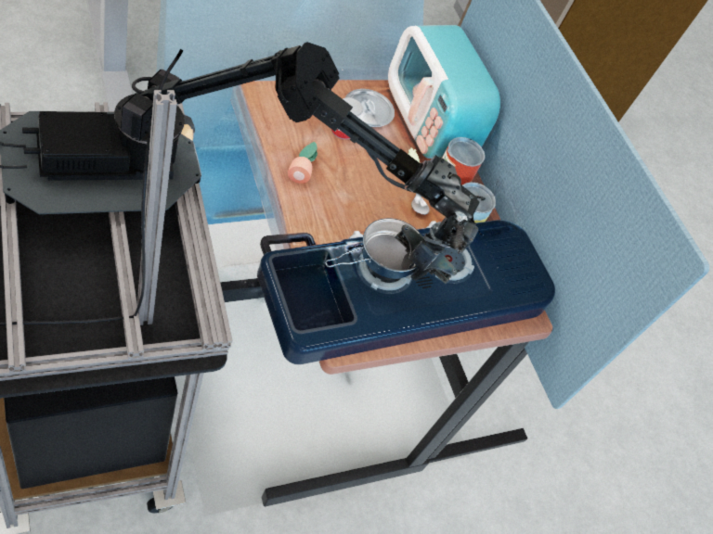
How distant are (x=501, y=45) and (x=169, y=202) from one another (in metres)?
0.63

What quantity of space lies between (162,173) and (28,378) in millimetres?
365

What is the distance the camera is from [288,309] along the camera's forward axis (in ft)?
3.73

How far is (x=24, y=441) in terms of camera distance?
1.28 m

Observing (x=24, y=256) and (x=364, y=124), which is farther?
(x=24, y=256)

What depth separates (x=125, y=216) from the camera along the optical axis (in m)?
1.22

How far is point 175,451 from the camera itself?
1.39m

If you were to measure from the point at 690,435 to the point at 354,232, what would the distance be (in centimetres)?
132.8

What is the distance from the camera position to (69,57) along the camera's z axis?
2307mm

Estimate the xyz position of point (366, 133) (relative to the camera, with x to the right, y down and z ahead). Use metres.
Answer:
(0.012, -0.171, 1.021)

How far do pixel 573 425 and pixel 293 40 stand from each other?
118.8 centimetres

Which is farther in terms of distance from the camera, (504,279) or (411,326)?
(504,279)

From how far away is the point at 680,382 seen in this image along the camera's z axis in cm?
221.1

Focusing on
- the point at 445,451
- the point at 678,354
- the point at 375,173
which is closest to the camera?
the point at 375,173

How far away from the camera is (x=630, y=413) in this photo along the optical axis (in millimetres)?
2105

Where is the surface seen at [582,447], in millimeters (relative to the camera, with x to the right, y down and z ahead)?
(570, 455, 2007)

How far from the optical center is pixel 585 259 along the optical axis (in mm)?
1232
